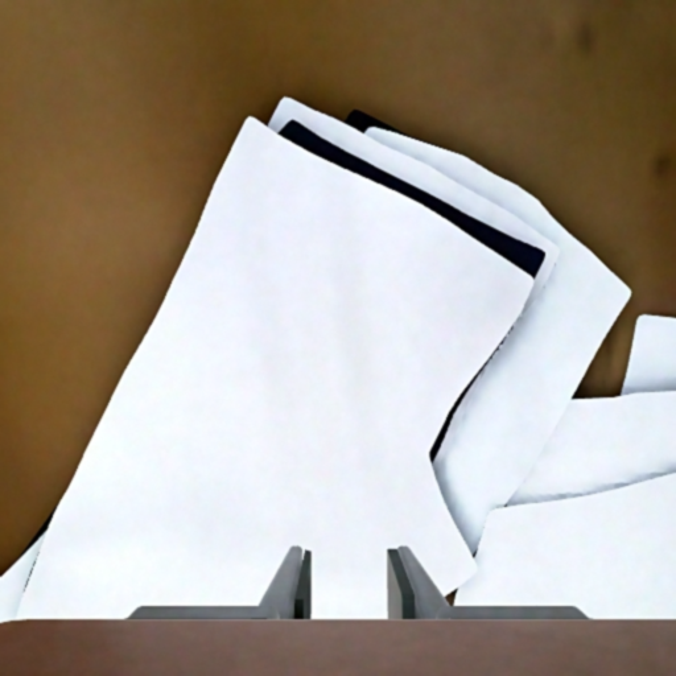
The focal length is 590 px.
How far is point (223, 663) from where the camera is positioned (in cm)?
7.7

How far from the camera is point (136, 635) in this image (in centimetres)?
8.6

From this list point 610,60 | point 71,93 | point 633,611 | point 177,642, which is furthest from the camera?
point 633,611

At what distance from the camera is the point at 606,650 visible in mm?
81

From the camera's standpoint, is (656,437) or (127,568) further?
(127,568)

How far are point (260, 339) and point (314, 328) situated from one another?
0.90 inches

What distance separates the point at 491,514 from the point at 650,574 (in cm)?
7.2

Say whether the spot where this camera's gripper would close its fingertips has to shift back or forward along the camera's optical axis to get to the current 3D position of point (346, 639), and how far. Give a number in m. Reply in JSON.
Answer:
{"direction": "back", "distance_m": 0.095}

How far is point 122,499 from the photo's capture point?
266 millimetres

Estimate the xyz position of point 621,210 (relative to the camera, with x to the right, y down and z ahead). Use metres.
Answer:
(0.110, -0.049, 0.229)

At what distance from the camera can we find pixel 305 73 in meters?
0.228

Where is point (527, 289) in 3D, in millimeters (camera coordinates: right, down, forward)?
(72, -18, 225)

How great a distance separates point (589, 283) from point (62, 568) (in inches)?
10.49

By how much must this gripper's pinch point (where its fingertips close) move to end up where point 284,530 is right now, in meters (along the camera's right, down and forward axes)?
(-0.027, 0.010, 0.081)

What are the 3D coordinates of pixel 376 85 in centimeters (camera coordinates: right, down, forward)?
(1.5, -9.7, 22.6)

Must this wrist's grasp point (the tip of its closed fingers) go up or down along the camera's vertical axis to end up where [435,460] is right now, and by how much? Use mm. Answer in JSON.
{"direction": "up", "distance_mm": 23}

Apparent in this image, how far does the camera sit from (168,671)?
0.245 ft

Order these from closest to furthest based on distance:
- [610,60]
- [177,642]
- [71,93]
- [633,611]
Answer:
[177,642]
[610,60]
[71,93]
[633,611]

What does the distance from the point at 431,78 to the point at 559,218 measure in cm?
7.3

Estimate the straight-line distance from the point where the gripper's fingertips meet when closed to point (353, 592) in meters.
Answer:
0.095

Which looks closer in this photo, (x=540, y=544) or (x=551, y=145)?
(x=551, y=145)

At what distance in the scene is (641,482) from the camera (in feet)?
0.801

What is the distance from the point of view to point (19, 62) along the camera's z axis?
9.36 inches

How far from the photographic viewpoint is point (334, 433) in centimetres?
24.7

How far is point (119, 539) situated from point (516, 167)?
0.236 meters

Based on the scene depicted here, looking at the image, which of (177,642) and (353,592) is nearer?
(177,642)

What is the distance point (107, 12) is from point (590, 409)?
0.815ft
